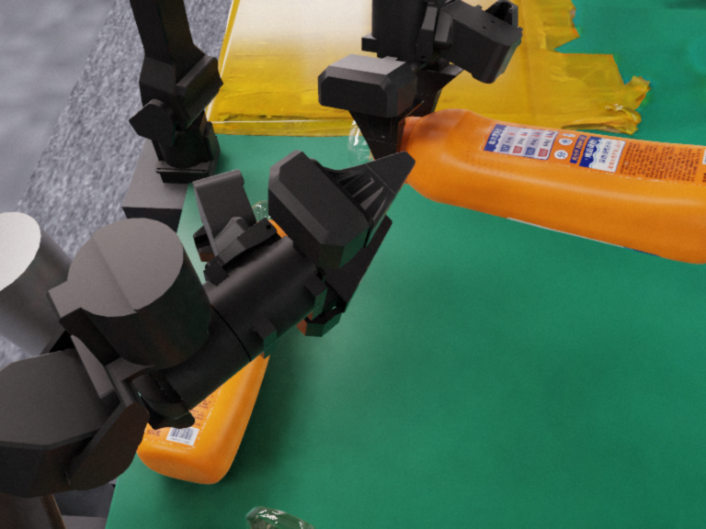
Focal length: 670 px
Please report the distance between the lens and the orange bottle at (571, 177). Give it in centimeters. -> 47.2 cm
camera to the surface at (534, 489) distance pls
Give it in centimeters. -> 60.7 cm
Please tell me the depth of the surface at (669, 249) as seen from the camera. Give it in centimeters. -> 46.2 cm
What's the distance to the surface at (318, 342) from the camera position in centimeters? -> 70.4 cm
